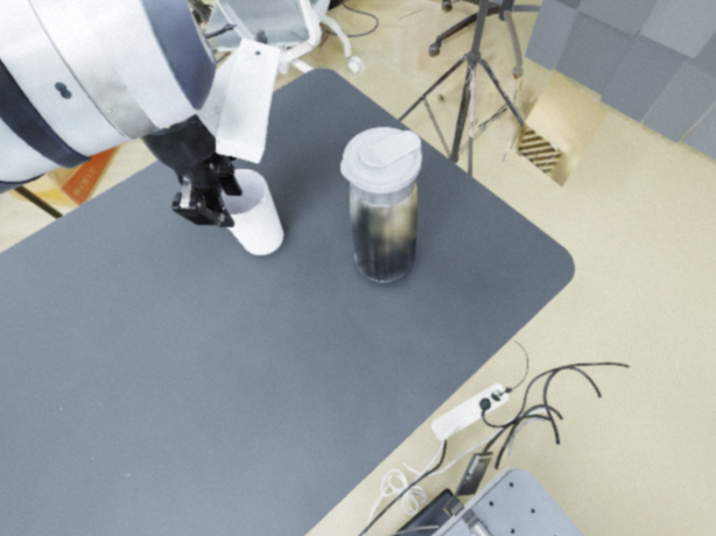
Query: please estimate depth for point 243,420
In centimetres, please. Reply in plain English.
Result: Point 243,420 has a depth from the camera of 53.8 cm.
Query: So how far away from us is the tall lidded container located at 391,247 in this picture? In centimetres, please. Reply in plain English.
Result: Looking through the camera, the tall lidded container located at 391,247 is about 51.7 cm away.
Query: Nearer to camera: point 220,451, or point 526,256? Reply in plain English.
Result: Of the two, point 220,451 and point 526,256, the one nearest the camera is point 220,451.
